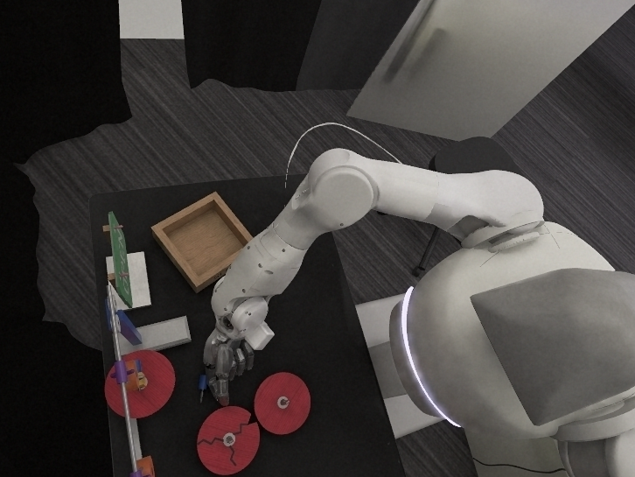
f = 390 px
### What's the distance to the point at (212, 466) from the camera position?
That's 774 millimetres.

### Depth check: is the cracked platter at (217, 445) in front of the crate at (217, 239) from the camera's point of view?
Yes

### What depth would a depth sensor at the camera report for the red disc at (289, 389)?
Around 867 millimetres.

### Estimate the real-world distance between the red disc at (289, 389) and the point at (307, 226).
414 millimetres or so.

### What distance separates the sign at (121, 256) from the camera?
It's 774 millimetres away.

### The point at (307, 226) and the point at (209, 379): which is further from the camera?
My answer is the point at (209, 379).

